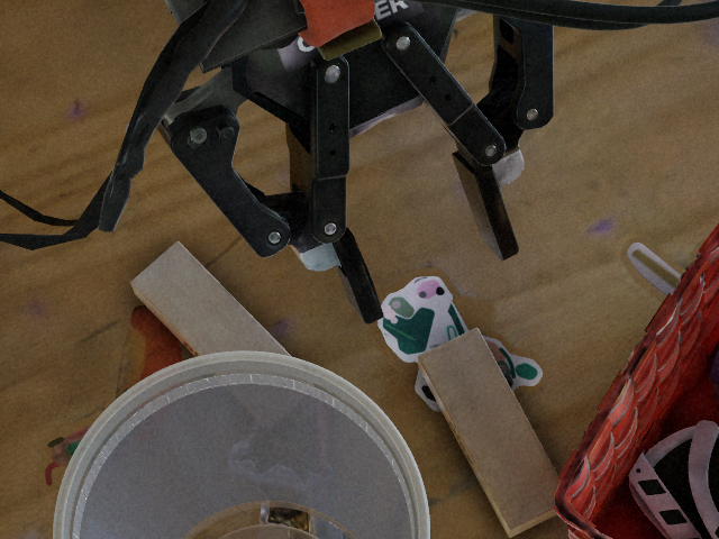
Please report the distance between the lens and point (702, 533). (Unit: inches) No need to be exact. 33 inches from the camera.
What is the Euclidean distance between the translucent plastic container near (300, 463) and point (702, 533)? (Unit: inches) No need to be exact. roughly 6 inches
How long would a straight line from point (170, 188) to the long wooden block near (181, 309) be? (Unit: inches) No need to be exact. roughly 2 inches
